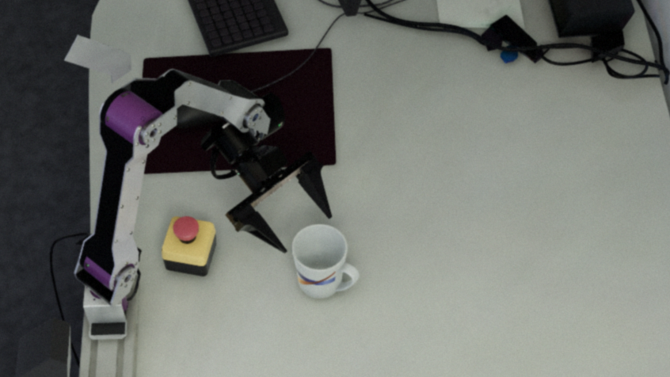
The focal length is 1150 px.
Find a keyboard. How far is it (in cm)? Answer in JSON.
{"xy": [245, 14], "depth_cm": 211.2}
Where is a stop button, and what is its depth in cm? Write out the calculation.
Location: (180, 245)
Edges: (164, 239), (213, 252)
Span in the image = sqrt((213 - 164)^2 + (252 - 239)^2) = 51 px
Real span: about 8.4 cm
Depth = focal length * real span / span in the image = 1150 * 8.4 / 51 = 189.4 cm
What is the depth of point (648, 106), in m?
1.938
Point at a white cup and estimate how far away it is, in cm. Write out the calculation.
Location: (325, 248)
Edges: (296, 269), (347, 250)
Span in the image = sqrt((347 - 296)^2 + (269 - 250)^2) = 54 px
Real span: about 8.4 cm
Depth = focal length * real span / span in the image = 1150 * 8.4 / 54 = 178.9 cm
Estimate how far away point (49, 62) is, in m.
3.114
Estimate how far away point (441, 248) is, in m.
1.823
